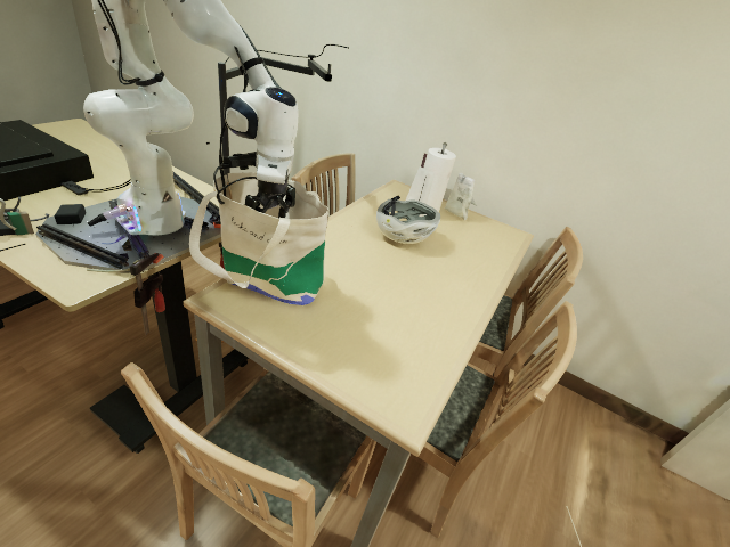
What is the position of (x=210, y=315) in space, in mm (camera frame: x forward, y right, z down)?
(1106, -429, 115)

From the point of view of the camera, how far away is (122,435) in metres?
1.454

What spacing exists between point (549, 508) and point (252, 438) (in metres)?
1.260

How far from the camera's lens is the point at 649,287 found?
1745mm

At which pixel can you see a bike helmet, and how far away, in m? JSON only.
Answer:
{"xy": [394, 227], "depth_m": 1.494}

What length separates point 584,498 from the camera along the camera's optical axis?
1683 millimetres

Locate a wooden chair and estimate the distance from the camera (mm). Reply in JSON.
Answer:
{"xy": [265, 460], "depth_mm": 1134}

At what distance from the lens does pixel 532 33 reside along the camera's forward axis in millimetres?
1570

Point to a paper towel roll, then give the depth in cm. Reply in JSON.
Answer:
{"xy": [432, 185], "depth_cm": 170.2}

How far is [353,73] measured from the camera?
80.20 inches

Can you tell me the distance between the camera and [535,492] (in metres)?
1.667

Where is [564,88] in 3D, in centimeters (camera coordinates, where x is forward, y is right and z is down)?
(159.3, 79.5, -74.1)

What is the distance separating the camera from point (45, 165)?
131.4 centimetres

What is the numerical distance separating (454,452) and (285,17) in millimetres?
2205

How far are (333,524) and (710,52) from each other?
6.835 feet

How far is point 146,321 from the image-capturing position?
117.4 cm

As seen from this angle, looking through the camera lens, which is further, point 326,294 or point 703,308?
point 703,308

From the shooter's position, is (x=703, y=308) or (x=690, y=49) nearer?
(x=690, y=49)

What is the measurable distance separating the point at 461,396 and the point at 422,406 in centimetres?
51.4
